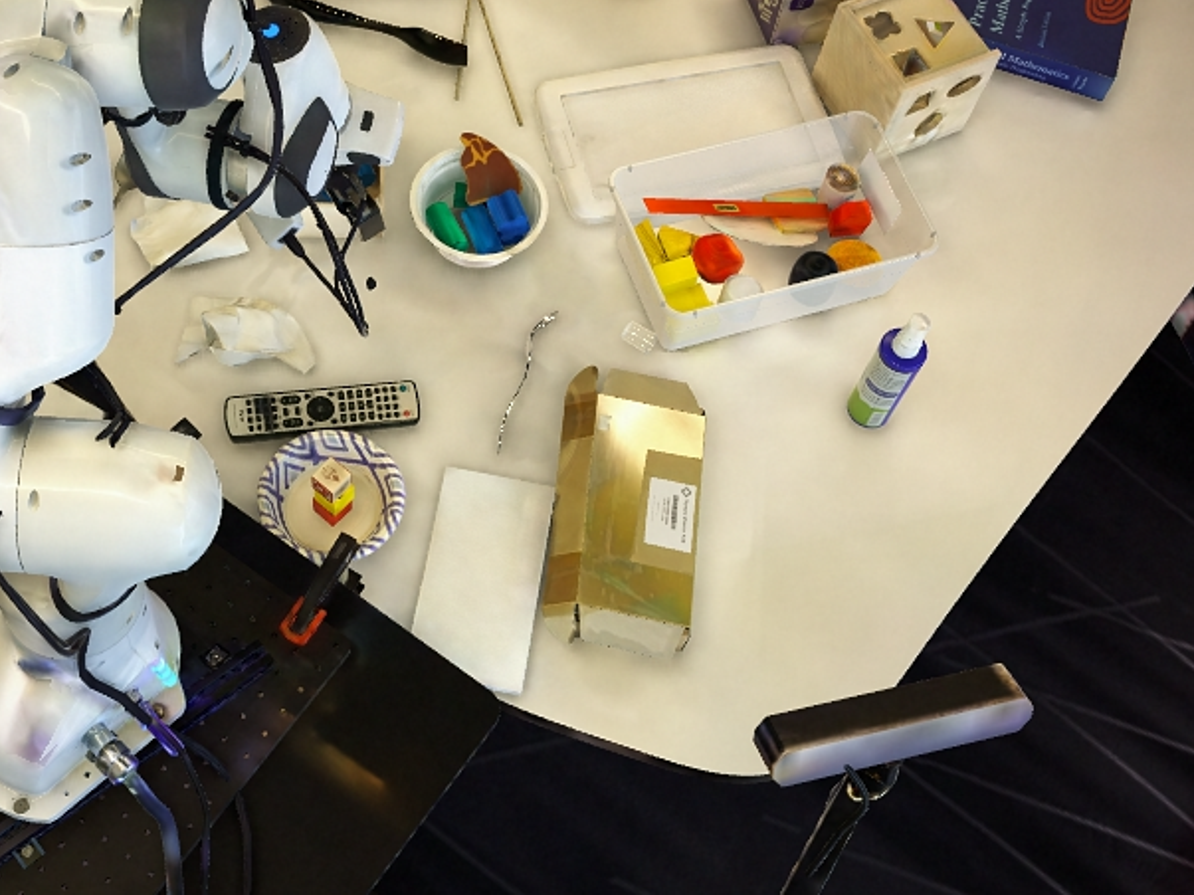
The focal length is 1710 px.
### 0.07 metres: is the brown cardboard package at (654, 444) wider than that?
yes

